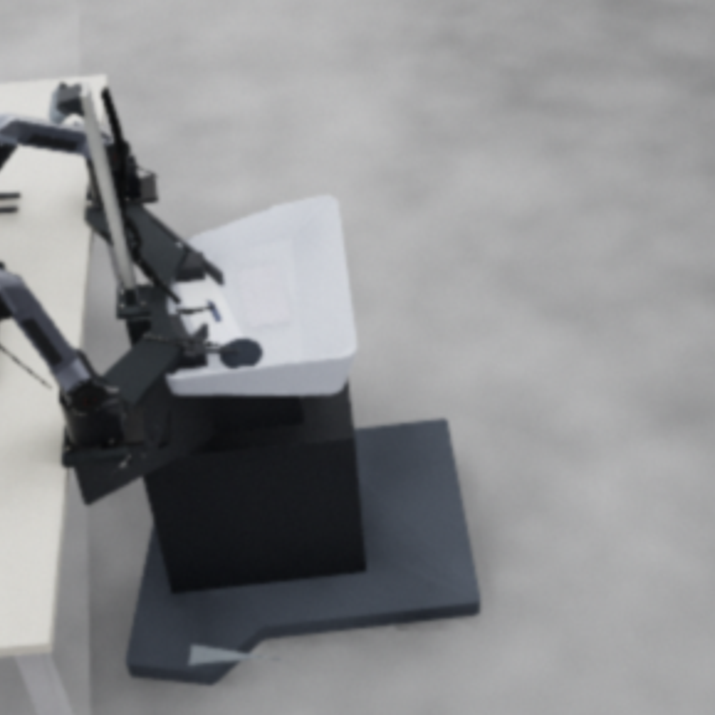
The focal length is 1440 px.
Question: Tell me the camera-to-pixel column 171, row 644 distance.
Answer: approx. 2.88 m

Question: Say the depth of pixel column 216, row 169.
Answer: approx. 4.00 m

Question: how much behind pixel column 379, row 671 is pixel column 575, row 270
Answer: approx. 0.75 m

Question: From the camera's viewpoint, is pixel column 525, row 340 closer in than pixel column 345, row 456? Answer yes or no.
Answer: no

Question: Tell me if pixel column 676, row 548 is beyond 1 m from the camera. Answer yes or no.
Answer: yes

